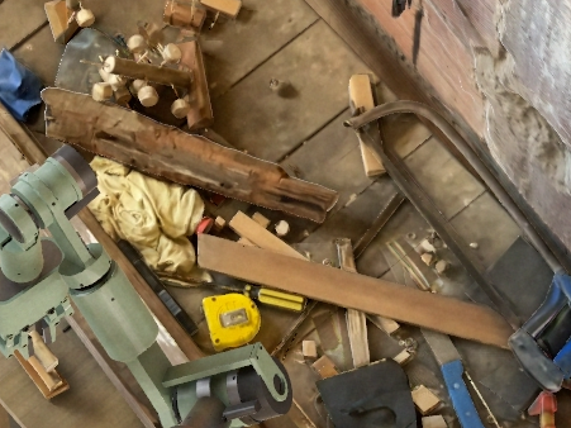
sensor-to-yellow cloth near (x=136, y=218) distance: 454 centimetres.
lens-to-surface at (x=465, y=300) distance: 452 centimetres.
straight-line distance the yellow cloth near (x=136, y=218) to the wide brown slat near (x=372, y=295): 29 centimetres.
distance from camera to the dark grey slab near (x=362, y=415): 446 centimetres.
